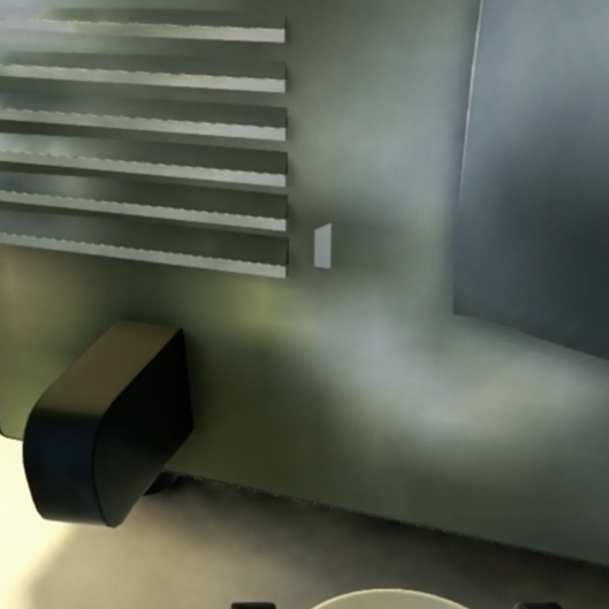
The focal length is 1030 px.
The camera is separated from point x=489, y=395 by 19.0 cm.
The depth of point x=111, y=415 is 18.1 cm.
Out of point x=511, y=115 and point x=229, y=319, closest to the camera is point x=511, y=115.
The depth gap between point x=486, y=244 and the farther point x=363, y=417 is 3.1 cm.
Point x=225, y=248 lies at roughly 19.4 cm from the camera.
